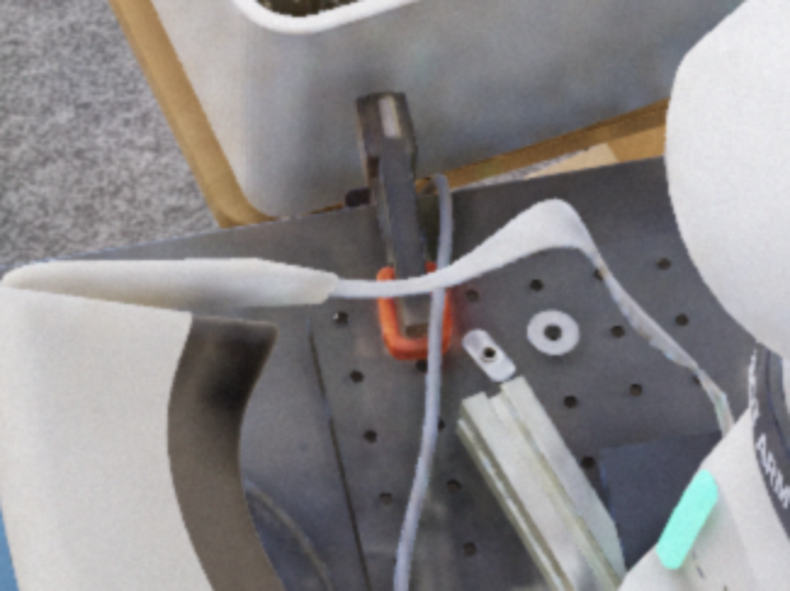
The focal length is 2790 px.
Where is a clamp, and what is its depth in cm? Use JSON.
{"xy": [377, 113], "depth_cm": 106.5}
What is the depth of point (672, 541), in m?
0.94
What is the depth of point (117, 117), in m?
2.02
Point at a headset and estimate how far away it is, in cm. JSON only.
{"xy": [137, 431], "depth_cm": 81.4}
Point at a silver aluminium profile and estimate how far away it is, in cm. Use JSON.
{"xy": [584, 533], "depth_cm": 99.0}
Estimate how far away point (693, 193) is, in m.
0.65
